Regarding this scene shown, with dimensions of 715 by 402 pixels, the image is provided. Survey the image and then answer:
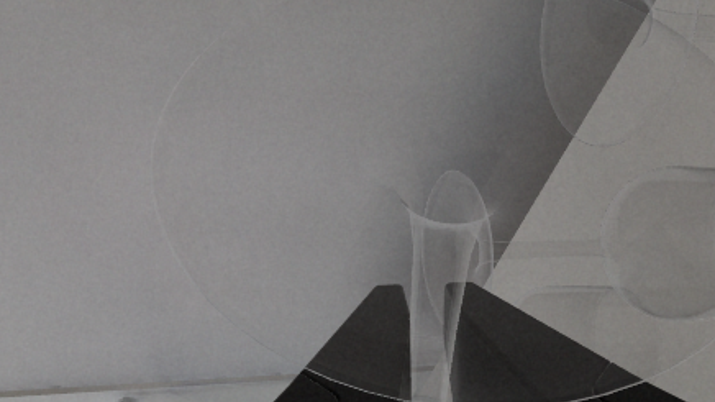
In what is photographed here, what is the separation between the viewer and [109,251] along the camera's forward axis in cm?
70.2

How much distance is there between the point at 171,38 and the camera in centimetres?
53.0

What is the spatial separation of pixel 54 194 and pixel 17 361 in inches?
11.62

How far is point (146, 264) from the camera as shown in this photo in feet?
2.395

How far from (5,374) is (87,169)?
0.365 metres

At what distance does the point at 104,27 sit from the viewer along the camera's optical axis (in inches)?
20.15

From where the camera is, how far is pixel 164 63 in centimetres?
54.6

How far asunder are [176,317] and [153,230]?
16.1 cm

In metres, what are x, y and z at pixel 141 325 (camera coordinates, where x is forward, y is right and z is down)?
(0.813, -0.242, 0.140)

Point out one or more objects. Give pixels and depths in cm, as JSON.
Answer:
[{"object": "clear wine glass", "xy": [605, 173], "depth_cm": 6.5}]

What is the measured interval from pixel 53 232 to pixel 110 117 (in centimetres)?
15.5

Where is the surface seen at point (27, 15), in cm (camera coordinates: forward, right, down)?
(49.3, -22.4, -12.6)

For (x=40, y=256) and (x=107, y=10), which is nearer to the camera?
(x=107, y=10)

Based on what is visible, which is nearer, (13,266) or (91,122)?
(91,122)

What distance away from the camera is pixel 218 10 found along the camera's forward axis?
0.521 meters

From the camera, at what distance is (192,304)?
2.627 feet

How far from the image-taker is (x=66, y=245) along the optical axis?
2.238ft

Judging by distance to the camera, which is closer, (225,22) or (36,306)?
(225,22)
